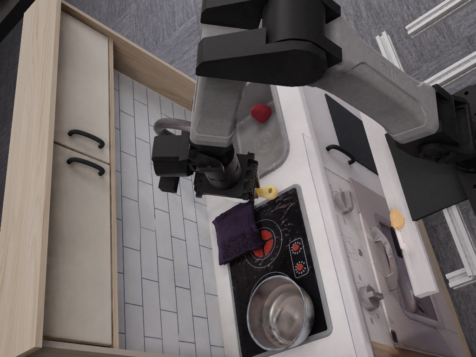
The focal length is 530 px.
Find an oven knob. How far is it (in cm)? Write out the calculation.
Position in the image: (369, 302)
Edges: (358, 291), (379, 304)
Apparent size = sqrt((379 - 358)**2 + (304 - 291)**2) = 25 px
Actual size ~ 4.2 cm
Distance = focal length * actual size / apparent size = 530 * 4.2 / 25 = 89.0 cm
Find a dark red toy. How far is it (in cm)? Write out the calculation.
Position in the image: (261, 113)
Edges: (254, 105), (268, 119)
Apparent size = sqrt((268 - 254)**2 + (119 - 105)**2) = 20 px
Actual size ~ 4.3 cm
Distance = focal length * actual size / apparent size = 530 * 4.3 / 20 = 114.0 cm
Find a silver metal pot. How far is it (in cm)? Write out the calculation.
Position in the image: (291, 305)
Edges: (253, 340), (303, 290)
Apparent size = sqrt((303 - 253)**2 + (340 - 290)**2) = 71 px
Actual size ~ 11.9 cm
Distance = focal length * actual size / apparent size = 530 * 11.9 / 71 = 88.8 cm
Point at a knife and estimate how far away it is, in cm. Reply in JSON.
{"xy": [270, 194], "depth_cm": 94.6}
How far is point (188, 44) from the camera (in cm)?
256.7
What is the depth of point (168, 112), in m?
1.181
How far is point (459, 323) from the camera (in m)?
1.323
